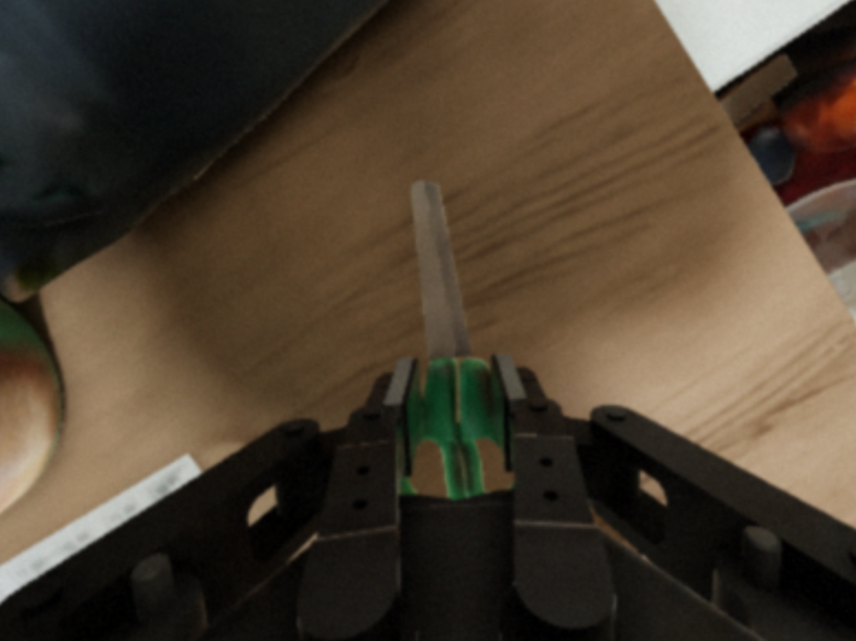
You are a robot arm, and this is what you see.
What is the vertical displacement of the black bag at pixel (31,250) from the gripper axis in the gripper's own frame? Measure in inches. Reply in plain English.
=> To bring the jaws onto the black bag at pixel (31,250) vertically in the wrist view, the gripper should travel 1.7 inches up.
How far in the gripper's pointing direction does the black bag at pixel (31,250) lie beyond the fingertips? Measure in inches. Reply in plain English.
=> The along-axis distance from the fingertips to the black bag at pixel (31,250) works out to 2.2 inches.
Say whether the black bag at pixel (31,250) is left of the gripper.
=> yes
